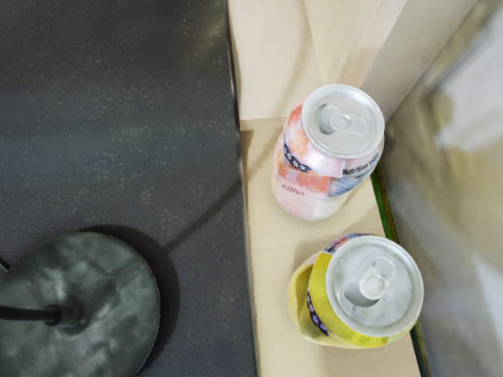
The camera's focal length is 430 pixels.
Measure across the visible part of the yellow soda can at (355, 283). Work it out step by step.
True size ≈ 6.4 cm
Edges: (355, 232), (355, 348)
Size in the image = 348 − 232 = 116 px
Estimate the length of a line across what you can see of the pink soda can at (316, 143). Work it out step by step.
True size ≈ 6.8 cm
Edges: (287, 117), (360, 183)
Size in the image = √((360 − 287)² + (183 − 117)²) = 98 px
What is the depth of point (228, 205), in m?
0.36
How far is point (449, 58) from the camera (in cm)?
80.3
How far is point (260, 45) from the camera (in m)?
0.41
